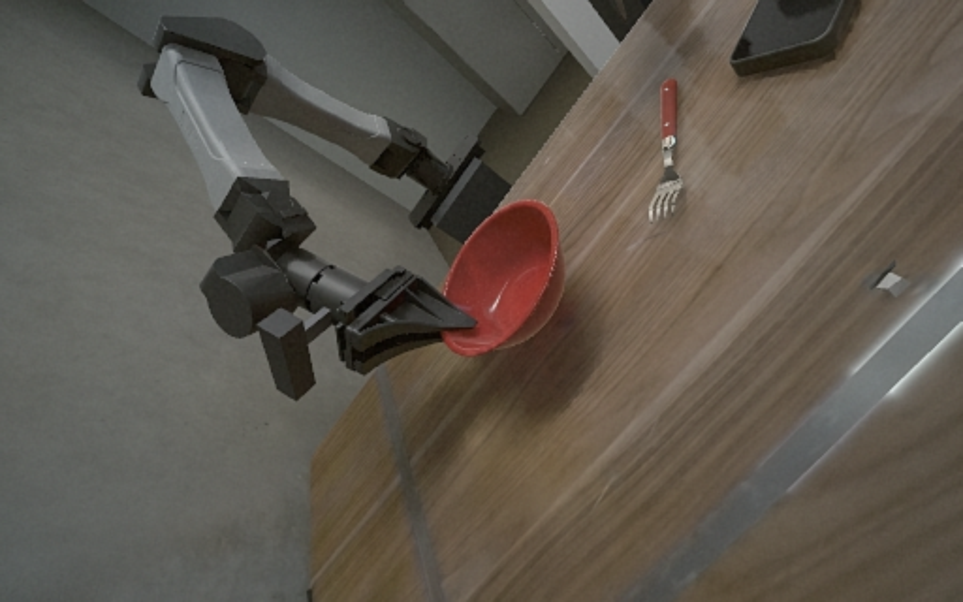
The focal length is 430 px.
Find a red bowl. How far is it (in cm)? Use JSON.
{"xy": [505, 292], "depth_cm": 47.2}
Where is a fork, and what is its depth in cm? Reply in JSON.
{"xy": [670, 134], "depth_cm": 42.3}
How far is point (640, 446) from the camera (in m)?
0.32
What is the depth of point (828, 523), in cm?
22.6
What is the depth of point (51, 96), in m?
1.20
